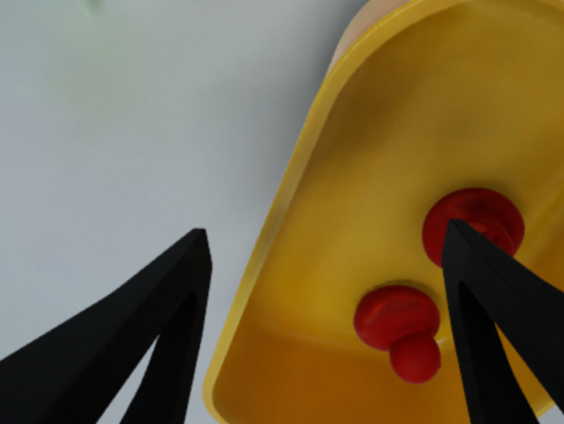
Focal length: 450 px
1. hmm, the red rubber duck at pixel [405, 313]... left of my hand or right?
Right
2. how far till the fingertips are even with the red rubber duck at pixel [405, 313]
Measure in mm.
Roughly 72 millimetres
3. Distance from the end of the fingers to the point at [29, 156], please. Measure in mm.
Roughly 164 millimetres
